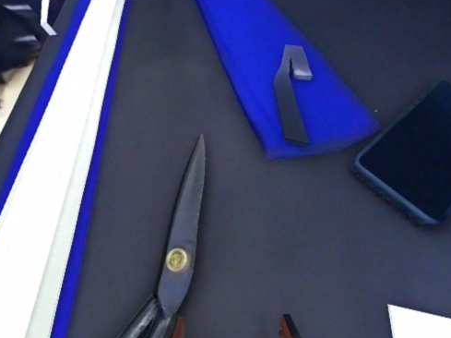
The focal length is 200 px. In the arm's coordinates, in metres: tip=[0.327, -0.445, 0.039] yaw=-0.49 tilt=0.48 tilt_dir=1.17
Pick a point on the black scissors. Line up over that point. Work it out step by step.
Black scissors: at (165, 295)
Spot straight below the gripper: (232, 318)
Error right in the picture ≈ -0.047 m
Error up in the picture ≈ 0.014 m
Picture right, in the arm's axes = (cos(yaw), sin(yaw)) = (cos(-0.49), sin(-0.49)) = (0.882, -0.471)
Picture up, in the arm's axes = (-sin(yaw), cos(yaw)) = (0.471, 0.882)
Move = error right * picture right + error up * picture up = -0.047 * (0.882, -0.471) + 0.014 * (0.471, 0.882) = (-0.035, 0.034) m
Goal = tip + move = (0.327, -0.445) + (-0.035, 0.034) = (0.292, -0.411) m
Distance to move = sqrt((-0.035)^2 + 0.034^2) = 0.049 m
Lined up before the move (within 0.02 m)? 0.049 >= 0.02, so no
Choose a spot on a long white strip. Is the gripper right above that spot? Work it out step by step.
Long white strip: at (9, 303)
Spot straight below the gripper: (232, 318)
Error right in the picture ≈ -0.167 m
Error up in the picture ≈ 0.009 m
Picture right, in the arm's axes = (cos(yaw), sin(yaw)) = (cos(-0.49), sin(-0.49)) = (0.882, -0.471)
Picture up, in the arm's axes = (-sin(yaw), cos(yaw)) = (0.471, 0.882)
Move = error right * picture right + error up * picture up = -0.167 * (0.882, -0.471) + 0.009 * (0.471, 0.882) = (-0.143, 0.087) m
Goal = tip + move = (0.327, -0.445) + (-0.143, 0.087) = (0.184, -0.358) m
Distance to move = sqrt((-0.143)^2 + 0.087^2) = 0.167 m
Lined up (within 0.02 m)? 0.167 >= 0.02, so no
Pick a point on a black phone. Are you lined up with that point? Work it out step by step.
Black phone: at (445, 135)
Spot straight below the gripper: (232, 318)
Error right in the picture ≈ 0.202 m
Error up in the picture ≈ 0.142 m
Picture right, in the arm's axes = (cos(yaw), sin(yaw)) = (cos(-0.49), sin(-0.49)) = (0.882, -0.471)
Picture up, in the arm's axes = (-sin(yaw), cos(yaw)) = (0.471, 0.882)
Move = error right * picture right + error up * picture up = 0.202 * (0.882, -0.471) + 0.142 * (0.471, 0.882) = (0.245, 0.030) m
Goal = tip + move = (0.327, -0.445) + (0.245, 0.030) = (0.572, -0.415) m
Distance to move = sqrt(0.245^2 + 0.030^2) = 0.247 m
Lined up (within 0.02 m)? 0.247 >= 0.02, so no
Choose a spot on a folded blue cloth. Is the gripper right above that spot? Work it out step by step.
Folded blue cloth: at (239, 3)
Spot straight below the gripper: (232, 318)
Error right in the picture ≈ 0.018 m
Error up in the picture ≈ 0.405 m
Picture right, in the arm's axes = (cos(yaw), sin(yaw)) = (cos(-0.49), sin(-0.49)) = (0.882, -0.471)
Picture up, in the arm's axes = (-sin(yaw), cos(yaw)) = (0.471, 0.882)
Move = error right * picture right + error up * picture up = 0.018 * (0.882, -0.471) + 0.405 * (0.471, 0.882) = (0.207, 0.349) m
Goal = tip + move = (0.327, -0.445) + (0.207, 0.349) = (0.534, -0.096) m
Distance to move = sqrt(0.207^2 + 0.349^2) = 0.406 m
Lined up (within 0.02 m)? 0.406 >= 0.02, so no
